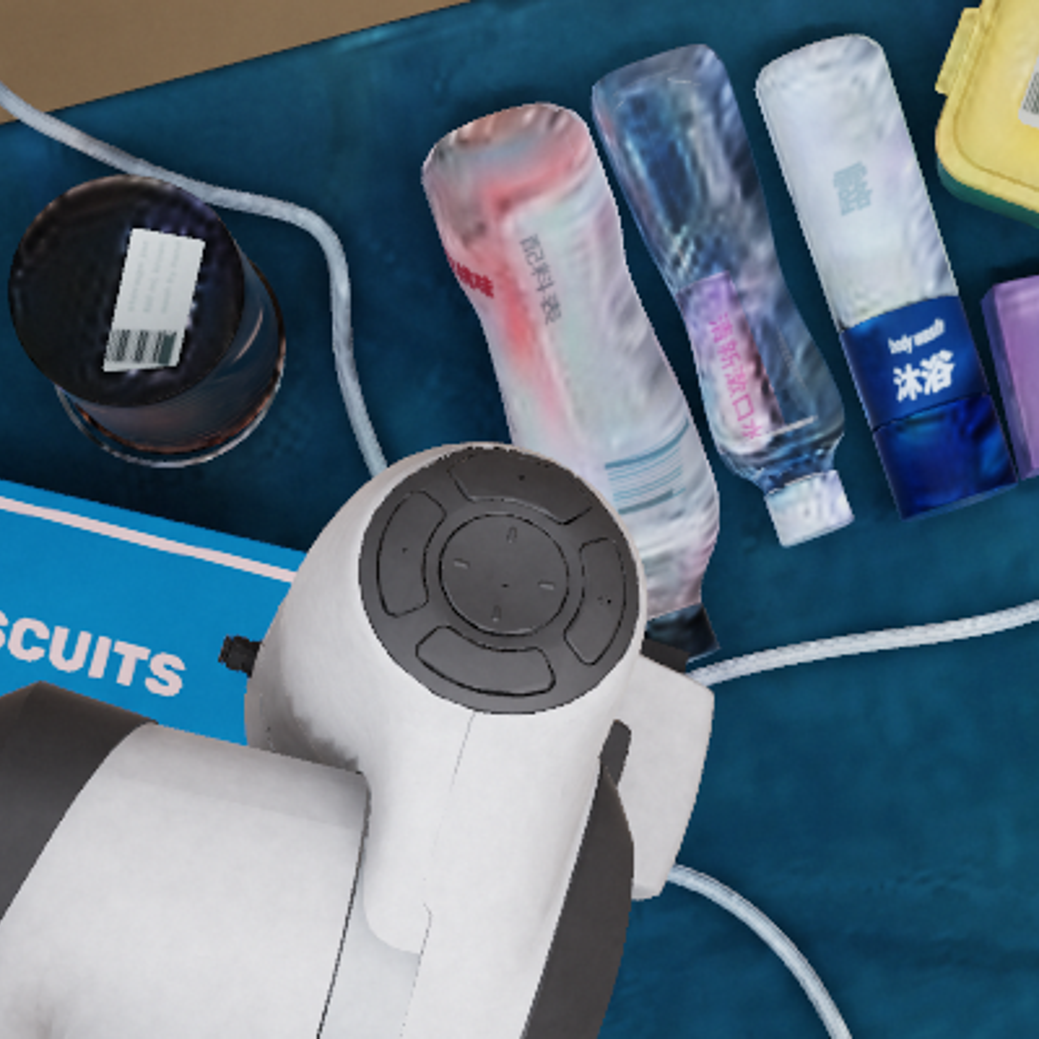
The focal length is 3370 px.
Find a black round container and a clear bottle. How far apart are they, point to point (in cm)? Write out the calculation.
Black round container: at (112, 268), depth ≈ 117.4 cm
Clear bottle: at (767, 357), depth ≈ 123.3 cm
Gap in the image plane ≈ 23.1 cm
Depth gap = 123.3 − 117.4 = 5.9 cm
Total distance = √(gap in the image plane² + depth gap²) = √(23.1² + 5.9²) = 23.8 cm
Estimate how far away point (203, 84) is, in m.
1.279
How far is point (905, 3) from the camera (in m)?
1.295
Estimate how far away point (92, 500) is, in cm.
126.2
